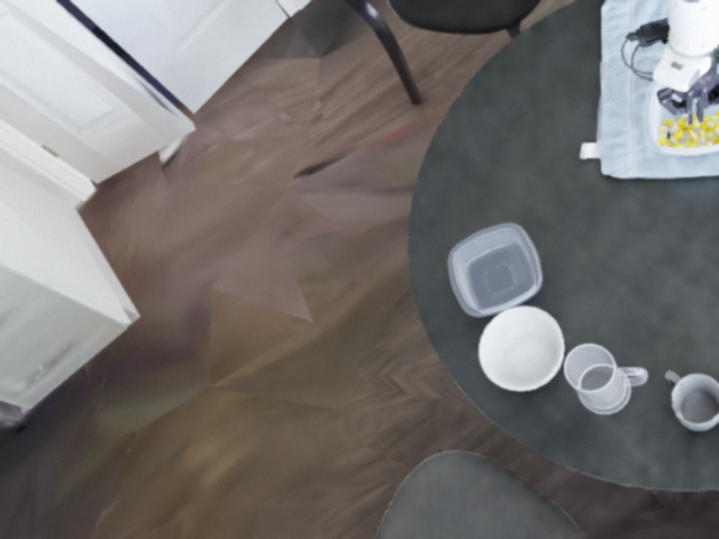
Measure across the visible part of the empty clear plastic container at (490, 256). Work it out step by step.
Physical span ≈ 18.0 cm
Edges: (451, 286), (538, 253)
Span in the image = √((538 - 451)² + (286 - 253)²) = 93 px
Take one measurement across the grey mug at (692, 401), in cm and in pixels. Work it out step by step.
Physical span ≈ 9.4 cm
Edges: (692, 374), (692, 430)
Span in the image = 430 - 374 = 56 px
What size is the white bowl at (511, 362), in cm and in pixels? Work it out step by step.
Physical span ≈ 16.0 cm
Edges: (478, 348), (563, 348)
Span in the image = 563 - 478 = 85 px
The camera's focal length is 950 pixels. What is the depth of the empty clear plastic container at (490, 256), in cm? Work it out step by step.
Depth = focal length · physical span / span in the image = 950 · 18.0 / 93 = 183.9 cm
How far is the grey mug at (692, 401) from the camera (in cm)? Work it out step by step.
Depth = focal length · physical span / span in the image = 950 · 9.4 / 56 = 159.5 cm
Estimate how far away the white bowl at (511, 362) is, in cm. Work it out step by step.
Depth = focal length · physical span / span in the image = 950 · 16.0 / 85 = 178.8 cm
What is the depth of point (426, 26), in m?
2.559
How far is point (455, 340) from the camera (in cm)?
190.5
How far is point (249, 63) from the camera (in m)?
3.357
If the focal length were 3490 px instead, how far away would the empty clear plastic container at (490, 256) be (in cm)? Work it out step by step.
Depth = focal length · physical span / span in the image = 3490 · 18.0 / 93 = 675.5 cm
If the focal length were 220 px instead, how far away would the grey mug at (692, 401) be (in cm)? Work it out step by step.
Depth = focal length · physical span / span in the image = 220 · 9.4 / 56 = 36.9 cm
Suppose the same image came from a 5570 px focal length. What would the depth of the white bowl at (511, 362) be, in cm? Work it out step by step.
Depth = focal length · physical span / span in the image = 5570 · 16.0 / 85 = 1048.5 cm
